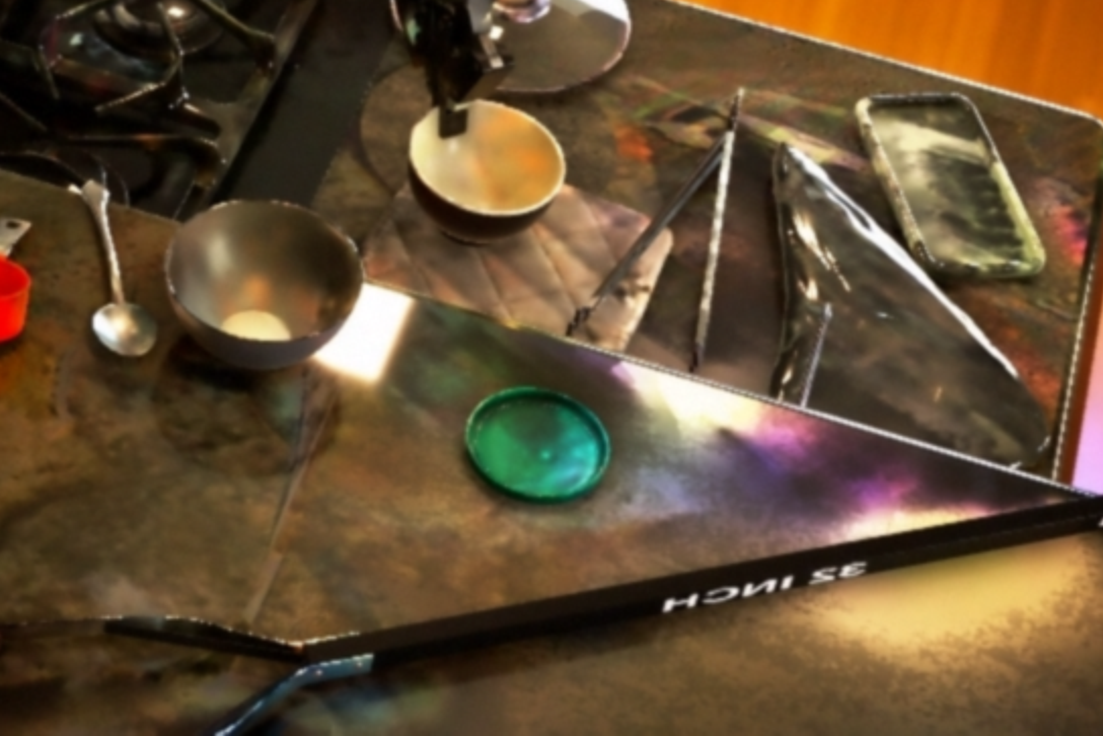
**Question:** 7.3 centimeters of clearance, enough for the green lid at (524, 432)? Write 1 for yes and 0 for no.
**Answer:** 0

